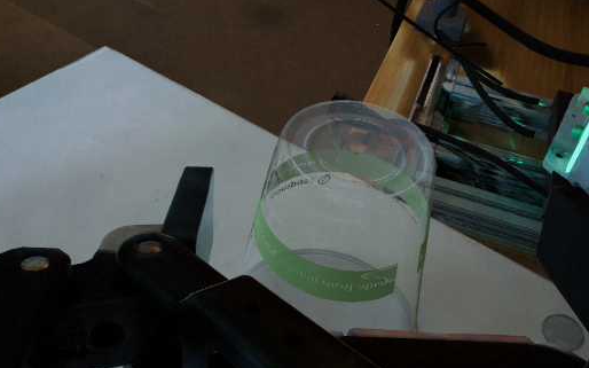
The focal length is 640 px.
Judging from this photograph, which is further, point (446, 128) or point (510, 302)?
point (446, 128)

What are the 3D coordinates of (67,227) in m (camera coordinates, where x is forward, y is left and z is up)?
(0.320, 0.114, -0.022)

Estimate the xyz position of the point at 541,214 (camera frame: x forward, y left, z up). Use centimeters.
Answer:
(63.4, -24.5, -3.1)

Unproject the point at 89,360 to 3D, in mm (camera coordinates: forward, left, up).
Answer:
(114, 36, -31)

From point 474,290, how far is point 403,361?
0.768 ft

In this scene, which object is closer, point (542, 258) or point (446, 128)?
point (542, 258)

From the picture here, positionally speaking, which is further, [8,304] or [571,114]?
[571,114]

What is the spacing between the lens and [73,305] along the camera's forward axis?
108mm

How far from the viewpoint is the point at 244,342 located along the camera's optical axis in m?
0.086

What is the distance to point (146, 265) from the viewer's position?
10.8 cm

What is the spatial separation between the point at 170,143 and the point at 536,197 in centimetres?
45.8

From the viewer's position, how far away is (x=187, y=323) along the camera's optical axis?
9.7 centimetres

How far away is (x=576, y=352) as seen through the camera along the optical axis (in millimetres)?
294

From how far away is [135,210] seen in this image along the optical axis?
0.333 metres

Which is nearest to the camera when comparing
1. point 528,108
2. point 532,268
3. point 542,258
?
point 542,258

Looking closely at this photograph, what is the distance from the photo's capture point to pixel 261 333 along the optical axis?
8.8 centimetres

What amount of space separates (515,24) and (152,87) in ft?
2.449

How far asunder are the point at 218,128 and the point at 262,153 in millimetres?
34

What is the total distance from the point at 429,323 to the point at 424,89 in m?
0.514

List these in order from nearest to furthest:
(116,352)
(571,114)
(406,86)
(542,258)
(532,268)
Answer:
(116,352), (542,258), (532,268), (571,114), (406,86)

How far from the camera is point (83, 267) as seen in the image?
116 millimetres

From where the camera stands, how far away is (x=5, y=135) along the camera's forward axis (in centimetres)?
36.5

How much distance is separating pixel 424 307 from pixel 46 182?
206mm
